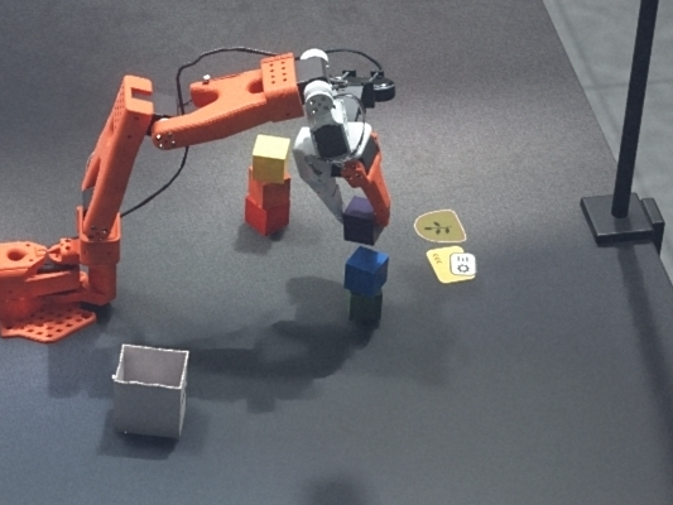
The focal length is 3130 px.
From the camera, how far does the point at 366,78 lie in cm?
277.2

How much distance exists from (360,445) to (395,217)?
1.029 ft

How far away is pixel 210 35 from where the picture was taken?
313.3 cm

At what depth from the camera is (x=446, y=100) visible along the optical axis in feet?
10.07

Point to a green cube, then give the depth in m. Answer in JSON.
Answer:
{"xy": [361, 308], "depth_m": 2.802}

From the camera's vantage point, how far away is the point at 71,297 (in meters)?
2.79

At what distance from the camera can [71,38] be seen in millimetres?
3117

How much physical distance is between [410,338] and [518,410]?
0.13m

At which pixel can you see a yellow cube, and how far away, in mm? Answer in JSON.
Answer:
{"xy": [264, 162], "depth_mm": 2847}

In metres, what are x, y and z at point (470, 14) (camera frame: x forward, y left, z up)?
(3.185, -0.136, 0.242)

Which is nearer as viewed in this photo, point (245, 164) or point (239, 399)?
point (239, 399)

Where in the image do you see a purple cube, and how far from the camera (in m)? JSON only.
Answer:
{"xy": [361, 220], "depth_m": 2.755}

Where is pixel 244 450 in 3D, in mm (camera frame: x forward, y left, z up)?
(2673, 79, -169)

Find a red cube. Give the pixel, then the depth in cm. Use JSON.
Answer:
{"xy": [272, 221], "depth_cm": 288.9}

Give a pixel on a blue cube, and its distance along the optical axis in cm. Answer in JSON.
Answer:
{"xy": [371, 272], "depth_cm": 277.1}

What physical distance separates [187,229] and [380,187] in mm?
243

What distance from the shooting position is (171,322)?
9.169 ft

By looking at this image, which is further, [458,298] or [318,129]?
[458,298]

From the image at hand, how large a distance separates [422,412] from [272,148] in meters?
0.30

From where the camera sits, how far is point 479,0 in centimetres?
320.5

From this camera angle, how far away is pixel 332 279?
2852mm

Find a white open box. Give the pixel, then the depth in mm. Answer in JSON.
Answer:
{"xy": [147, 374], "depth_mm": 2699}
